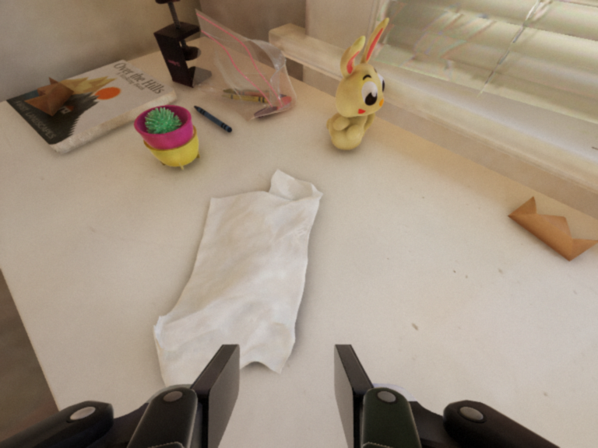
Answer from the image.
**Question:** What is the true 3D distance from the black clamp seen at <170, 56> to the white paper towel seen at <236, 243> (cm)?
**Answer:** 35.3 centimeters

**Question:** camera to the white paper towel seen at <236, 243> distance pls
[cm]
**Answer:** 22.7 centimeters

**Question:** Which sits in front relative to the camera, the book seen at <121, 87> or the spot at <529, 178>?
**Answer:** the spot at <529, 178>

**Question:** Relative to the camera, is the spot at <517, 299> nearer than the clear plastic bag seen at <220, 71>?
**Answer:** yep

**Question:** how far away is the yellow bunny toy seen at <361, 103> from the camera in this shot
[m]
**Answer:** 0.262 meters

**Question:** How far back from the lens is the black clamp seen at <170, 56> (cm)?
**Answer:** 38.4 centimeters

